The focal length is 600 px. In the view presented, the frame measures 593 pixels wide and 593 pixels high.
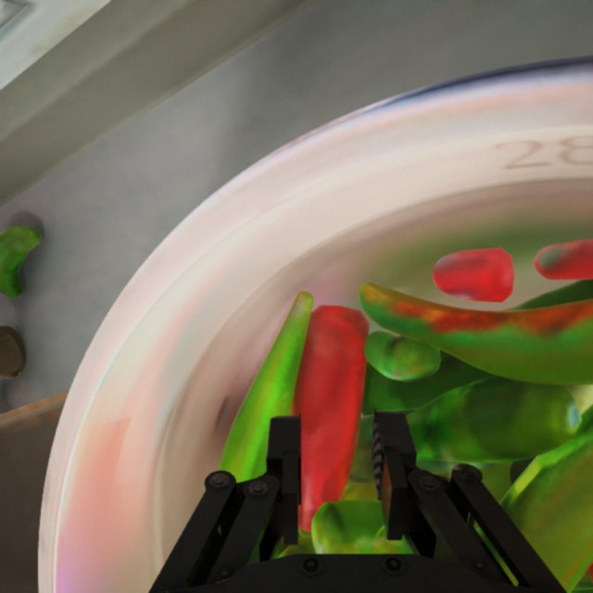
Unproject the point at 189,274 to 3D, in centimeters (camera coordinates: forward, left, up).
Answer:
(14.3, 2.6, 0.5)

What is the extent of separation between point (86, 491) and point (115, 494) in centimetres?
1.2

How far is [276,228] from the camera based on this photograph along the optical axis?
0.462 ft

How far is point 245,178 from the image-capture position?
131 mm

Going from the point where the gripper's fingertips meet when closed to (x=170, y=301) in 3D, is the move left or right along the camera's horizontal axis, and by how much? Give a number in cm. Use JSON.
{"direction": "left", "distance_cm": 4.3}

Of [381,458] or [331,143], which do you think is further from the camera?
[381,458]

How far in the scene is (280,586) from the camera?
116 mm

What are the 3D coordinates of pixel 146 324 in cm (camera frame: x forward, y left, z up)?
(15.2, 3.8, -0.7)

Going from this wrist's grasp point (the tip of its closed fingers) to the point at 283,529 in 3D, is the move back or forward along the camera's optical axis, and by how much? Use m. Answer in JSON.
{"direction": "back", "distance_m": 0.027}

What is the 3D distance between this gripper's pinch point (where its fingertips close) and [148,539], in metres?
0.078

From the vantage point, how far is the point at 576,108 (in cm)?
9.8

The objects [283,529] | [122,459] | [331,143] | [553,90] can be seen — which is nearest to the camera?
[553,90]

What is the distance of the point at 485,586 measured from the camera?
4.55 inches

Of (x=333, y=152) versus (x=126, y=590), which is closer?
(x=333, y=152)

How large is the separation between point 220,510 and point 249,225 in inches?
2.58

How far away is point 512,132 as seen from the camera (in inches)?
4.12

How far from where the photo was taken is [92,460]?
172 millimetres

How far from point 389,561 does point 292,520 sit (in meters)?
0.033

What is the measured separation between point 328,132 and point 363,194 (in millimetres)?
20

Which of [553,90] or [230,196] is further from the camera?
[230,196]

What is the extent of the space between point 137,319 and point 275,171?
52 mm

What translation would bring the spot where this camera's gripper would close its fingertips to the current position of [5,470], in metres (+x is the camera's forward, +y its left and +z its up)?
(0.505, 0.343, -0.159)

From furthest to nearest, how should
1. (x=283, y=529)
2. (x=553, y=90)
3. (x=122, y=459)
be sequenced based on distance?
(x=122, y=459) → (x=283, y=529) → (x=553, y=90)

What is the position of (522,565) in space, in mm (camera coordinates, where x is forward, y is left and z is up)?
(123, -46, -55)

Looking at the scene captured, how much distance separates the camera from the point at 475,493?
140 millimetres

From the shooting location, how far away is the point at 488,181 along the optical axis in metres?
0.132
